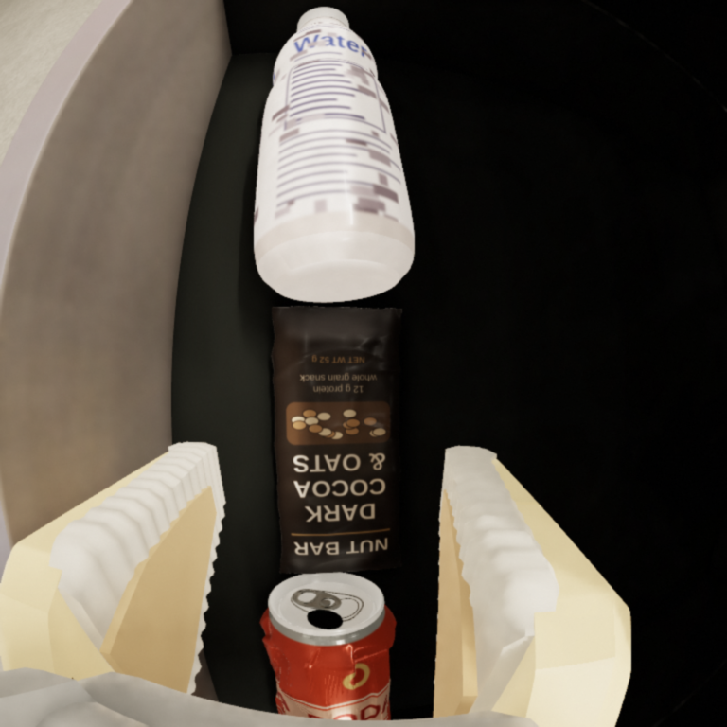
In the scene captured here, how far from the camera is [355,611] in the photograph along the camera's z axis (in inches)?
5.08

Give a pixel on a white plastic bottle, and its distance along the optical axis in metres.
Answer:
[314, 160], 0.110 metres

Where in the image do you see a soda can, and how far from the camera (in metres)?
[316, 676], 0.103 metres

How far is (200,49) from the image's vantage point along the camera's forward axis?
125mm

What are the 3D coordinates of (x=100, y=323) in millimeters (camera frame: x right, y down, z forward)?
(-87, -13, 95)

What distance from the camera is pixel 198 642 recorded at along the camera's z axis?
0.06 metres

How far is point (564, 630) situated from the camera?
2.8cm

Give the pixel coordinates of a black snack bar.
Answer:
[346, 491]

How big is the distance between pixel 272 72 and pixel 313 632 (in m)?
0.32

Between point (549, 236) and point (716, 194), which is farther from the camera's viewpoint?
point (716, 194)

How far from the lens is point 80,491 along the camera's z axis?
78 mm

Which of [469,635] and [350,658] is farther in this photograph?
[350,658]

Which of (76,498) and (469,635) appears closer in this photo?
(469,635)

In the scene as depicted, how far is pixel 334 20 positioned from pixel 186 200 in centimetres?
14.6

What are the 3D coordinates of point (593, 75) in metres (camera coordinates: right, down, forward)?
(0.180, -0.226, 0.170)

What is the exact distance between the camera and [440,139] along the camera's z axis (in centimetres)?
19.3

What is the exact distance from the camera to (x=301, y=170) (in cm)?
11.0

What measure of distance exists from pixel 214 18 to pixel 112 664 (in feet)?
0.90

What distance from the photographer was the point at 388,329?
0.543 feet

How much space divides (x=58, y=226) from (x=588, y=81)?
343 millimetres
